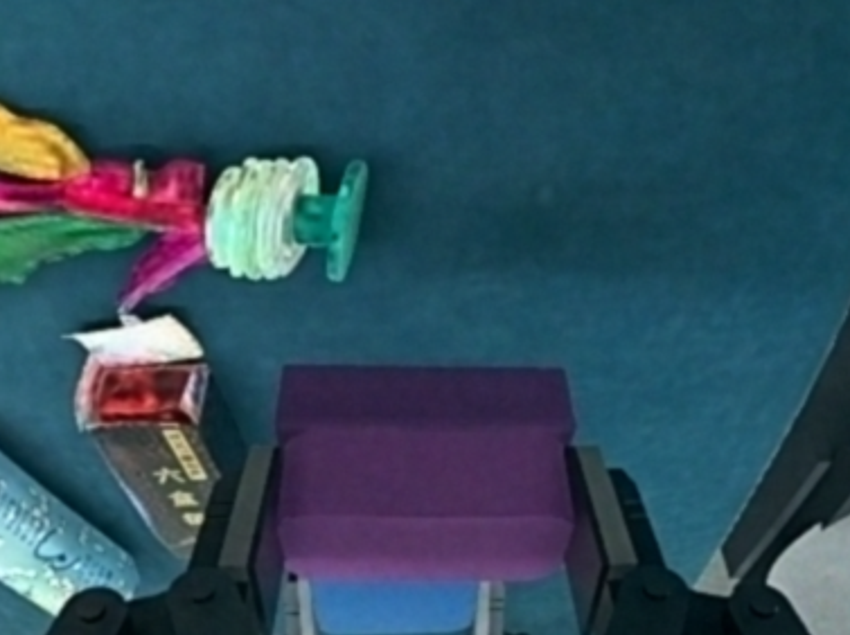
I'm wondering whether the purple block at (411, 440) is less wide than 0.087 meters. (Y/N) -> Y.
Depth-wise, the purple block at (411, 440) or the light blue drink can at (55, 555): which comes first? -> The purple block.
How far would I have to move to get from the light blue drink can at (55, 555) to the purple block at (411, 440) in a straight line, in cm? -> 28.0 centimeters.
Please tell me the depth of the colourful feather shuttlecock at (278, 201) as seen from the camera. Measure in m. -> 0.214 meters.
